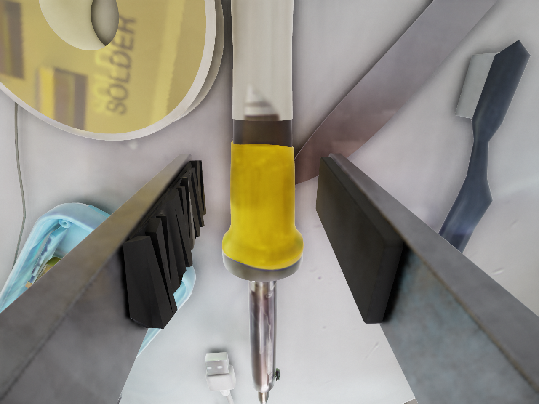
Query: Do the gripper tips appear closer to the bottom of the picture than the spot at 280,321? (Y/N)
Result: N
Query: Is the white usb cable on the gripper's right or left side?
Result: left
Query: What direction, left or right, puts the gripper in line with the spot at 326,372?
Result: right
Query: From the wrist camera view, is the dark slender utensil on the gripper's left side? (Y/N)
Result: N
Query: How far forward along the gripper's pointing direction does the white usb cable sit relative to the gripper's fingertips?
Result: 1.1 centimeters
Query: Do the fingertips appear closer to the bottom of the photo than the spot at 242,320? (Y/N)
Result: N
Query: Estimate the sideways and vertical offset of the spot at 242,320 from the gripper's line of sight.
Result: 1.1 centimeters left, 8.7 centimeters down
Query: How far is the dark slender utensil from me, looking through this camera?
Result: 8.2 centimeters
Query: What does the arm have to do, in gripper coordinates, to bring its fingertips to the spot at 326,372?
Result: 3.9 centimeters right, 13.6 centimeters down, 1.8 centimeters forward
